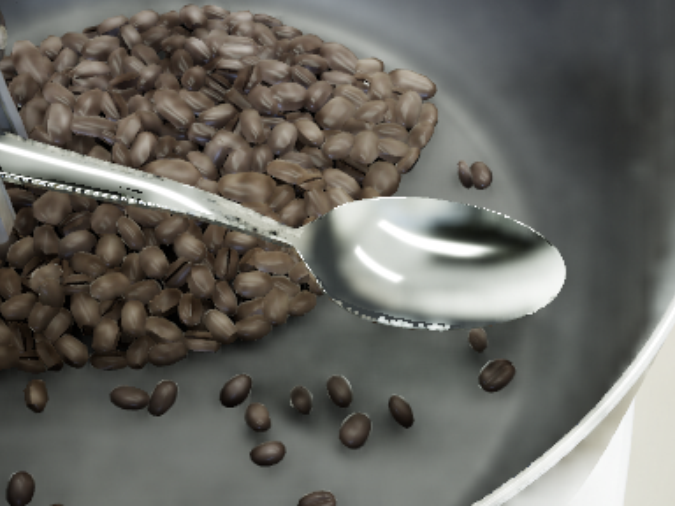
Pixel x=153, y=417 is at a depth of 36 cm.
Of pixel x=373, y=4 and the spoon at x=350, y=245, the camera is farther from pixel x=373, y=4.
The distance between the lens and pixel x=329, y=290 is 34 cm.
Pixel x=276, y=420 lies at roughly 36 cm from the camera.
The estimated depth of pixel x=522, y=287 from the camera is 34 cm.
